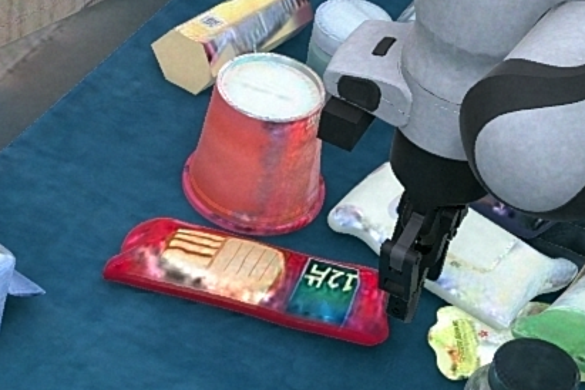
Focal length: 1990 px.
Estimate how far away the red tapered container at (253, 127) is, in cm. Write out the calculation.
Physical size ≈ 15.0 cm
Opposite edges: (252, 234), (255, 52)
Size in the image = √((255 − 252)² + (234 − 52)²) = 182 px
Distance from the camera = focal length × physical size ÷ size in the image = 1990 × 15.0 ÷ 182 = 164.0 cm
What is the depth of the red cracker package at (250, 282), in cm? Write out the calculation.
Physical size ≈ 5.8 cm
Opposite edges: (243, 312), (260, 242)
Size in the image = √((260 − 243)² + (312 − 242)²) = 72 px
Distance from the camera = focal length × physical size ÷ size in the image = 1990 × 5.8 ÷ 72 = 160.3 cm
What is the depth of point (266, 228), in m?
1.643
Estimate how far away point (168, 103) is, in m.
1.755
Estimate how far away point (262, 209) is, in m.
1.637
